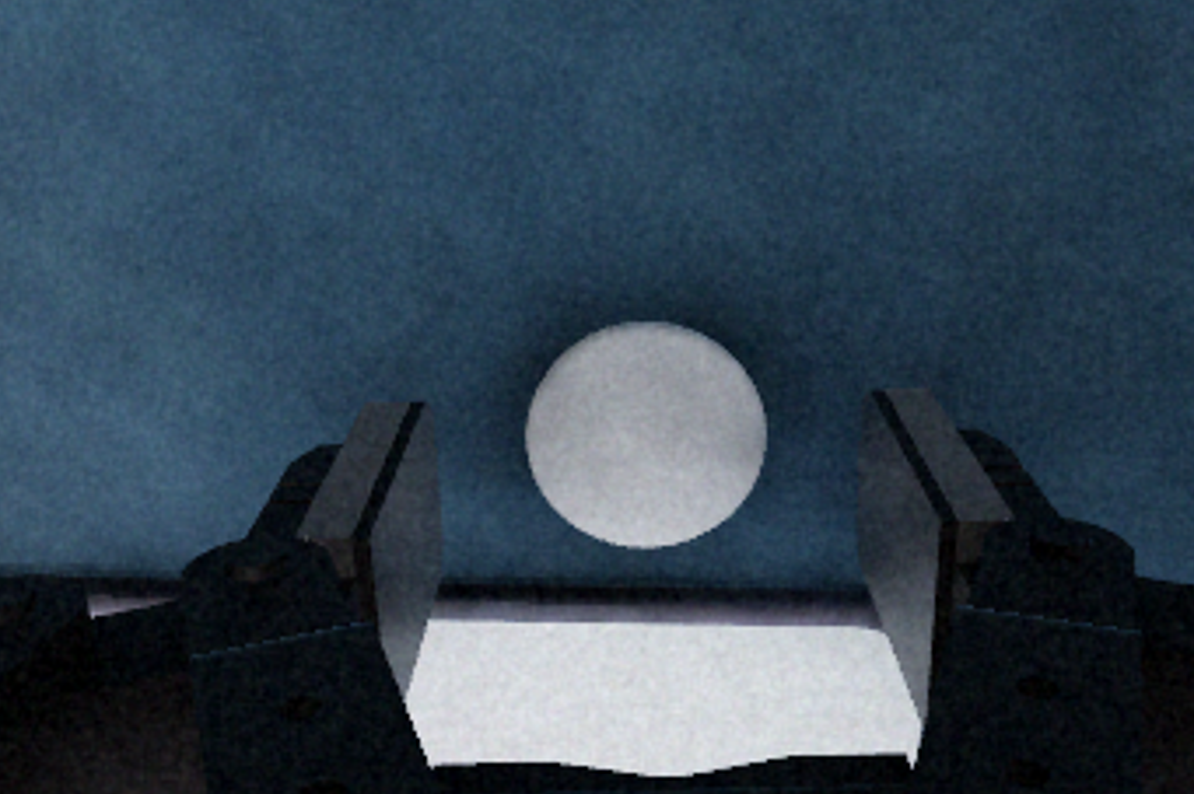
Input: To pick up the white disc, how wide is it across? Reply in plain English.
Output: The span of the white disc from edge to edge is 3 centimeters.
Input: Let me know the depth of the white disc. Reply in plain English.
Output: The depth at the white disc is 16 centimeters.
